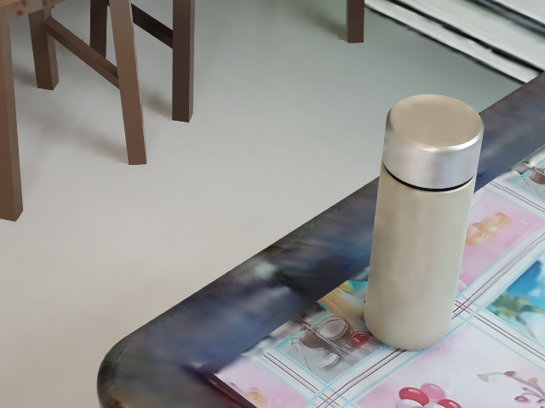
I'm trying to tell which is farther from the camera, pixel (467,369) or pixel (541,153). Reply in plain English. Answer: Of pixel (467,369) and pixel (541,153), the camera is farther from pixel (541,153).
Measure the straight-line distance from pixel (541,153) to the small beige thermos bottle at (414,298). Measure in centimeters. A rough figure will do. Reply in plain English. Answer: The real-world distance between pixel (541,153) and the small beige thermos bottle at (414,298) is approximately 29 cm.
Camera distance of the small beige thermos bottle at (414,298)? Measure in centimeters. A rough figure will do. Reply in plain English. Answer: The z-distance from the camera to the small beige thermos bottle at (414,298) is 91 cm.
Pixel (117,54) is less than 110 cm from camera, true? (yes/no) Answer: no
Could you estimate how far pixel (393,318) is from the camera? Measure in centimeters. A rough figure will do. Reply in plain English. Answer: Seen from the camera, pixel (393,318) lies at a depth of 93 cm.
